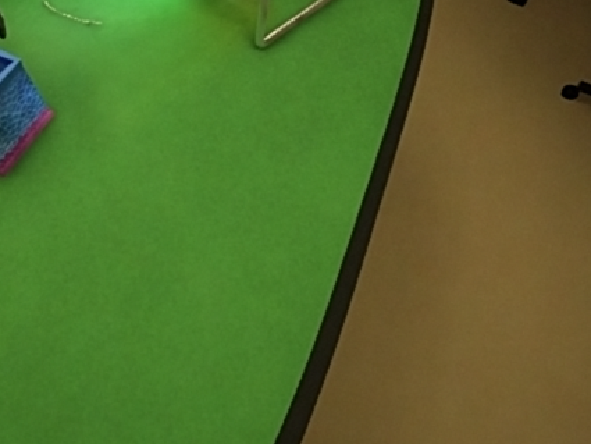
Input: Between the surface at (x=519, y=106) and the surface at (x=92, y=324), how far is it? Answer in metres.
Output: About 1.81 metres.
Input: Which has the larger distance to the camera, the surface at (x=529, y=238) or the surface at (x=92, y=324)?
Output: The surface at (x=529, y=238).
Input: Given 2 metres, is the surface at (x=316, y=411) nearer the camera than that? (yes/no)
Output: Yes.
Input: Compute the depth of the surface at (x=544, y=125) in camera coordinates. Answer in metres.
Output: About 1.98 metres.
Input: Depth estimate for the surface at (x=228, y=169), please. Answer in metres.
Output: About 0.79 metres.
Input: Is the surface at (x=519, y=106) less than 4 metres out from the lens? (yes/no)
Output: Yes.
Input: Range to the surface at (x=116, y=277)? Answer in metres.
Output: About 0.69 metres.
